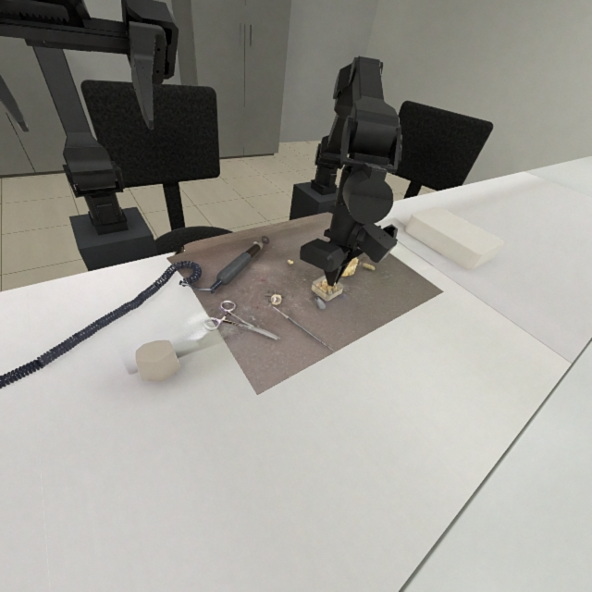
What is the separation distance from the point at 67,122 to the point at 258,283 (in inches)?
16.66

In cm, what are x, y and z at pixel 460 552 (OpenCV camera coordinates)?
(17.2, 26.9, 29.4)

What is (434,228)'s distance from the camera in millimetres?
725

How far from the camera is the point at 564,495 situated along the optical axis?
13.71 inches

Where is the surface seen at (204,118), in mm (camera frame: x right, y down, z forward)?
(-323, -627, 994)

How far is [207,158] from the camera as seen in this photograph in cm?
108.4

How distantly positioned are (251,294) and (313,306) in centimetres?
11.9

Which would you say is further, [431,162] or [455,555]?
[431,162]

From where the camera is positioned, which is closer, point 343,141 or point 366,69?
point 343,141

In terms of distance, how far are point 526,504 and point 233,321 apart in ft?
1.49

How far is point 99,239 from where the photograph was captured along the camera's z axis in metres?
0.59

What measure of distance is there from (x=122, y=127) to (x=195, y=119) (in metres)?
0.23

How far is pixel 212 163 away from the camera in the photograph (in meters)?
1.10

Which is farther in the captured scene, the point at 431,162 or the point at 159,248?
the point at 431,162

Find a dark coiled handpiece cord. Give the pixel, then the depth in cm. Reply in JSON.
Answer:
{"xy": [89, 330], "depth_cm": 41.1}

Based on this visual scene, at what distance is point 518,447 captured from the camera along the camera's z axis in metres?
0.39

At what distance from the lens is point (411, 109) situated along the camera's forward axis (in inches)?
49.23

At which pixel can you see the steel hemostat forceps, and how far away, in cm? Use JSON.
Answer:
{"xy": [265, 333], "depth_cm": 45.9}

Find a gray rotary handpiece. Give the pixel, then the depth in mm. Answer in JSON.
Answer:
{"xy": [227, 273], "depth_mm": 519}

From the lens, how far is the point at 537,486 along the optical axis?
352 millimetres
